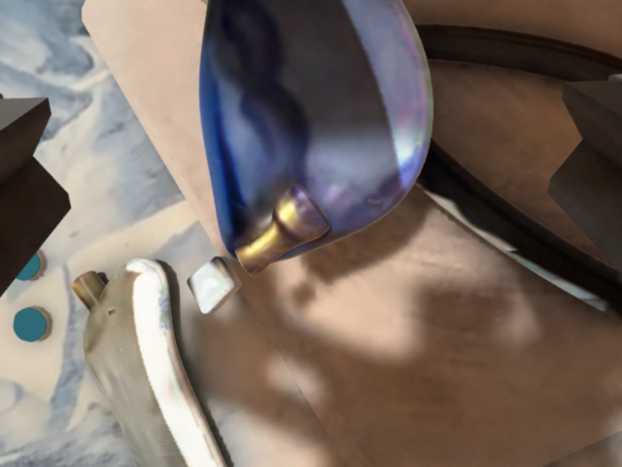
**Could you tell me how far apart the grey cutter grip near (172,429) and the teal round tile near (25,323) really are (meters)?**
approx. 0.07 meters

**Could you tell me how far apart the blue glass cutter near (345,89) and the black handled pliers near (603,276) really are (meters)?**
approx. 0.12 meters

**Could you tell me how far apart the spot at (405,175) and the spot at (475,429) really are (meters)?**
approx. 0.13 meters

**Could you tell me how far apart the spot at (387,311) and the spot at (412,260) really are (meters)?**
approx. 0.02 meters

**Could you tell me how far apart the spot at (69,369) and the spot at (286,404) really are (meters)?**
approx. 0.09 meters

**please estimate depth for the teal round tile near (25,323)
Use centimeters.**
approx. 25 centimeters

